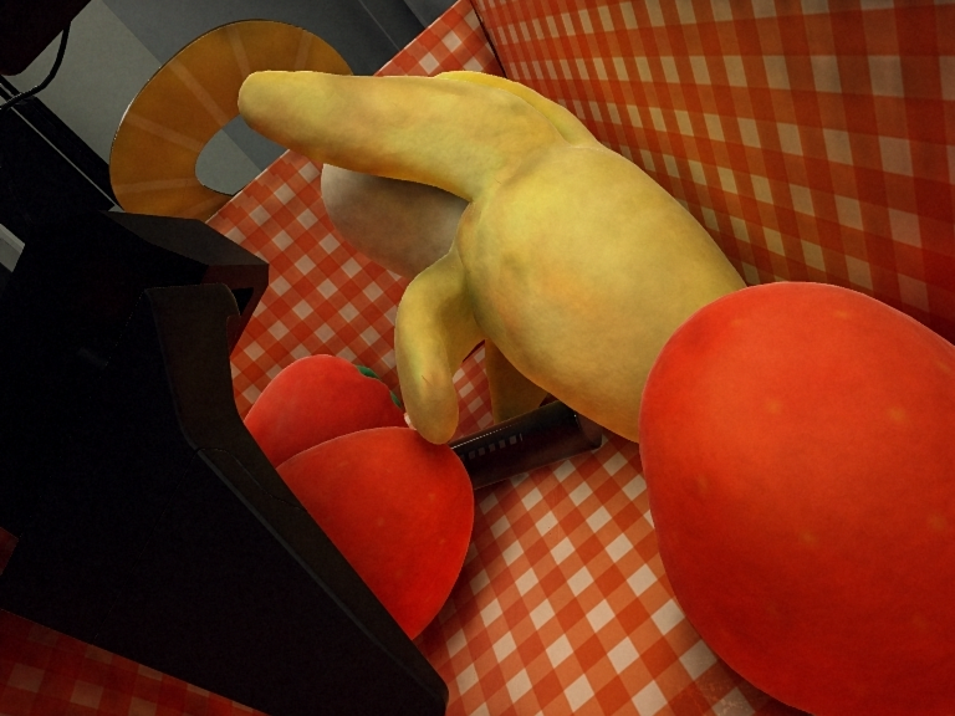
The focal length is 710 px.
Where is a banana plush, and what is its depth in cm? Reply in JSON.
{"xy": [561, 259], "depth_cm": 13.0}
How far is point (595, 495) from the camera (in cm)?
16.0
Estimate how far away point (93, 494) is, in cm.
10.8
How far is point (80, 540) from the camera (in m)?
0.110
